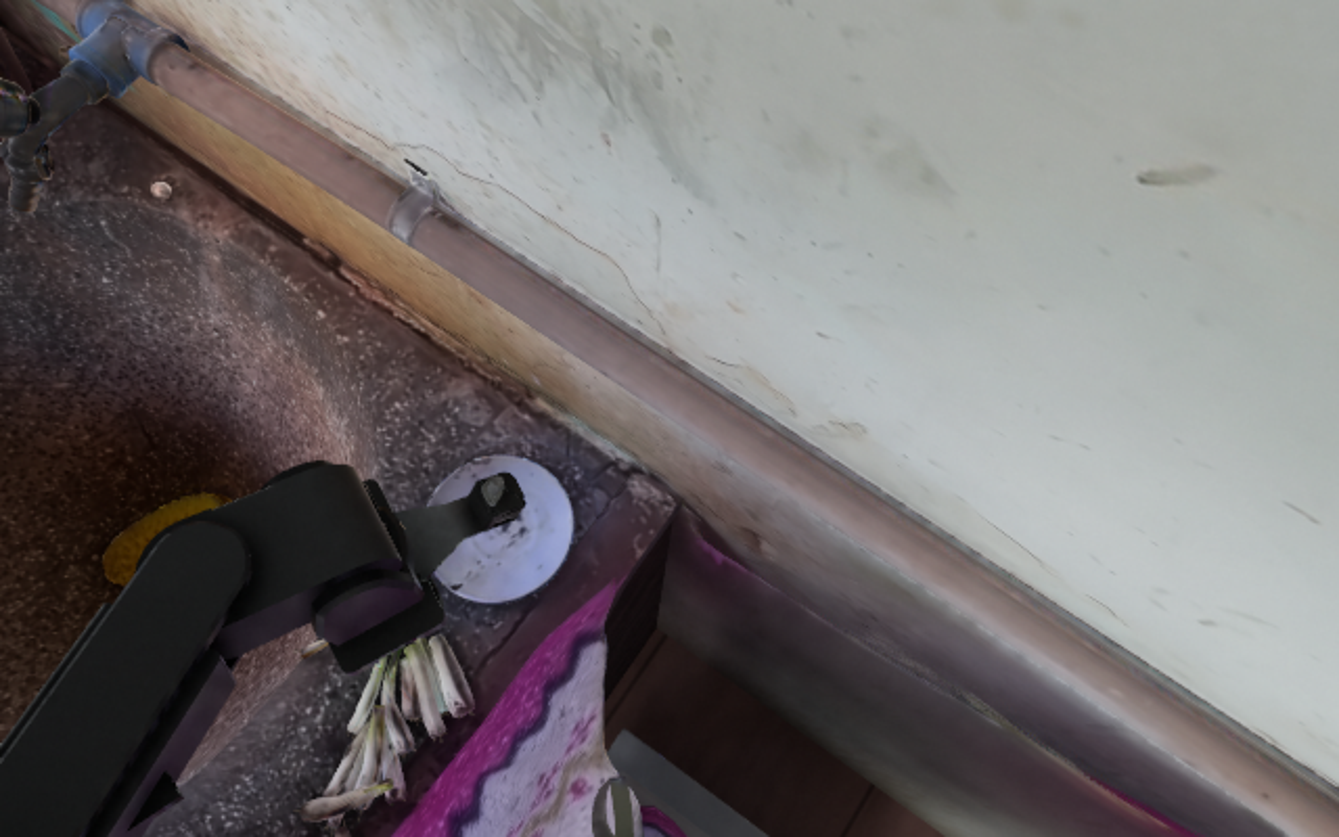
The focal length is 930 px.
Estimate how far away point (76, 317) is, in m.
0.823
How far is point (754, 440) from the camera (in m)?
0.445
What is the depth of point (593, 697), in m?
0.525
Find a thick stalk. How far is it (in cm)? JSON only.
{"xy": [465, 702], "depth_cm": 62.4}
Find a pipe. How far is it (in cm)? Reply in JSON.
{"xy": [833, 494], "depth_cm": 43.7}
